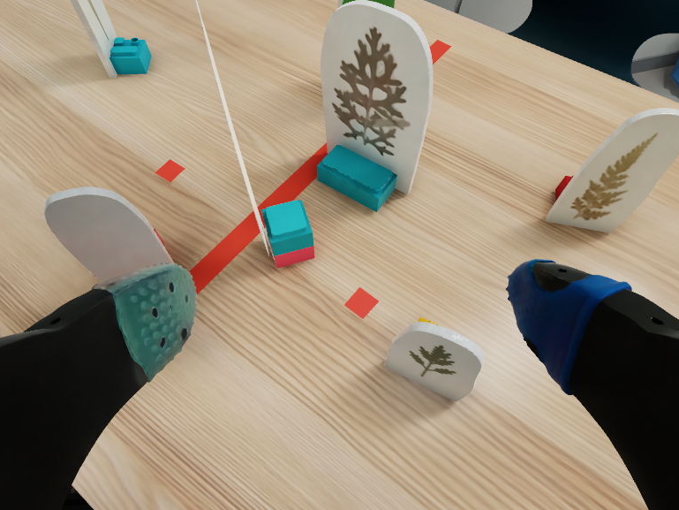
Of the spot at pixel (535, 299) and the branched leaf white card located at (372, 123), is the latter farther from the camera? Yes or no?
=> yes
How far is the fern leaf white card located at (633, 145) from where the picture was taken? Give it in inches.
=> About 10.8 inches from the camera.
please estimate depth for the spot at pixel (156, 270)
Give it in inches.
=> Estimated at 4.2 inches.
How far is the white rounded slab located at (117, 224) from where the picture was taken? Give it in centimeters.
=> About 25.1 centimeters.
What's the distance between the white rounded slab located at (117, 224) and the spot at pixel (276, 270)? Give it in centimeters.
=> approx 11.7 centimeters
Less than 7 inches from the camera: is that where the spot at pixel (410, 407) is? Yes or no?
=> no
